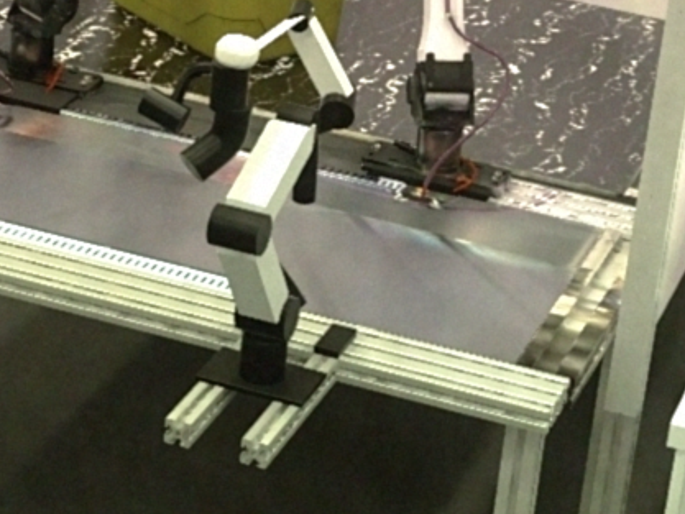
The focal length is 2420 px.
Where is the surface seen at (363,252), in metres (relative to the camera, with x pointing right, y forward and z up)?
(0.027, 3.067, 0.006)

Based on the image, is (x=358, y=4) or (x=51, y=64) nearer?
(x=51, y=64)

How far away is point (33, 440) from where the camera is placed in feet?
13.304

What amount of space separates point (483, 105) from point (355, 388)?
90.5 centimetres

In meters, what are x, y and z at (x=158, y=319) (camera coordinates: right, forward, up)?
(-0.217, 2.872, -0.074)

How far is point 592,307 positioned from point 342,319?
0.333 metres

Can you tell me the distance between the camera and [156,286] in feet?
9.610

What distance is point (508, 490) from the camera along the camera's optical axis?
285.5 centimetres

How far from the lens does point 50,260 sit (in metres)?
2.966

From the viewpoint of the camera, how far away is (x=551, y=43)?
3.802m

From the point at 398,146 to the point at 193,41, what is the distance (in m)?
0.464

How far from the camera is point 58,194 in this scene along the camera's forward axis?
10.288 feet

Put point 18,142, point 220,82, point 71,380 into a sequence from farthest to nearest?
point 71,380 → point 18,142 → point 220,82

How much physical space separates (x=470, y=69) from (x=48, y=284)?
2.248 ft

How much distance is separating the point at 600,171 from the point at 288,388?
0.824 metres

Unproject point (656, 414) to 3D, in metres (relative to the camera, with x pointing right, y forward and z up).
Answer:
(0.561, 4.319, -0.282)

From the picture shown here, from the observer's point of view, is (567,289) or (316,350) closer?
(316,350)

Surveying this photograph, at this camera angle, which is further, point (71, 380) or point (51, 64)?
point (71, 380)

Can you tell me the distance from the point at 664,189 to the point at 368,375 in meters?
0.413

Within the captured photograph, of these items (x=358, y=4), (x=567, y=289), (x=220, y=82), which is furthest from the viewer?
(x=358, y=4)

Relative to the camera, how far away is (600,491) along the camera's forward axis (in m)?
3.107

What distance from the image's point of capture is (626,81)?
3688 mm

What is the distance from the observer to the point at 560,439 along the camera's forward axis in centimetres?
421.2
